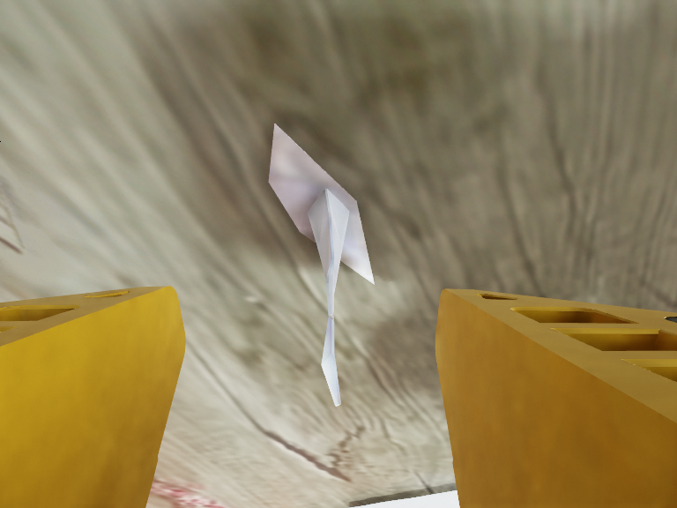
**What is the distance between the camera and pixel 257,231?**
136 mm from the camera.

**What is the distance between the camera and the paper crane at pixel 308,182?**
122 mm from the camera.

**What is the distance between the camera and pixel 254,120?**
112 mm from the camera.

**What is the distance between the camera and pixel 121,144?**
116 mm from the camera.

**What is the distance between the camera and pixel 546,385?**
36 mm from the camera.

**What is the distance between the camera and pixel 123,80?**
105 mm from the camera.

